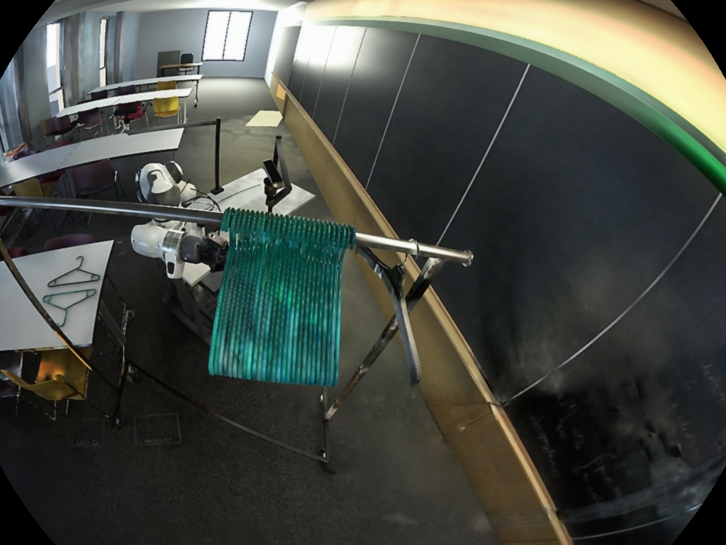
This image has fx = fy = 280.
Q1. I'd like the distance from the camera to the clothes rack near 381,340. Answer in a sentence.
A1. It's about 80.9 centimetres away.

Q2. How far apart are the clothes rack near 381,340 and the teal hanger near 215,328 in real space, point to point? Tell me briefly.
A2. Roughly 48.2 centimetres in a straight line.

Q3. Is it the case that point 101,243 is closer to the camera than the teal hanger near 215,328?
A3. no

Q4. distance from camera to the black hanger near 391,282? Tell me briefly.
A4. Looks like 62.7 centimetres.

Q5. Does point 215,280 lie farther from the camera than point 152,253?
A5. yes

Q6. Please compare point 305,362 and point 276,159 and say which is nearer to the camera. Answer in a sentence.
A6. Point 305,362 is closer.

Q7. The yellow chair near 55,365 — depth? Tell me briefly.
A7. Roughly 90.3 centimetres.

